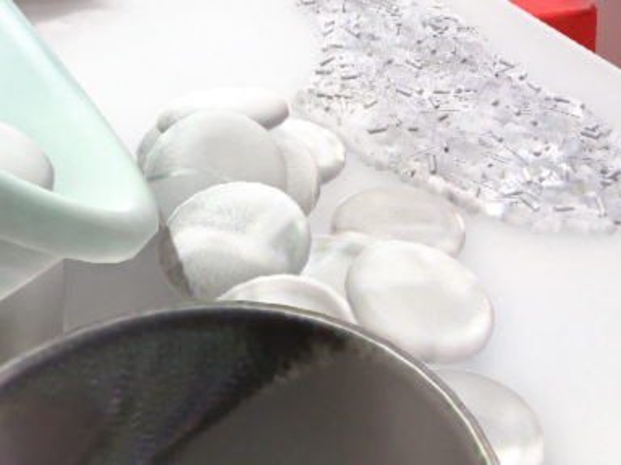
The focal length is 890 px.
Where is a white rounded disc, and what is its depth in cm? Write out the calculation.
Position in the image: (220, 234)
Endpoints: (158, 258), (305, 216)
Size in the image = √((305 − 158)² + (258 − 216)²) = 153 px
Real size ≈ 4.5 cm
Distance = focal length × real size / size in the image = 890 × 4.5 / 153 = 26.2 cm
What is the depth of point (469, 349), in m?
0.25
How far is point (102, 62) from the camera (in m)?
0.39
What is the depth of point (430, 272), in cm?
26.0
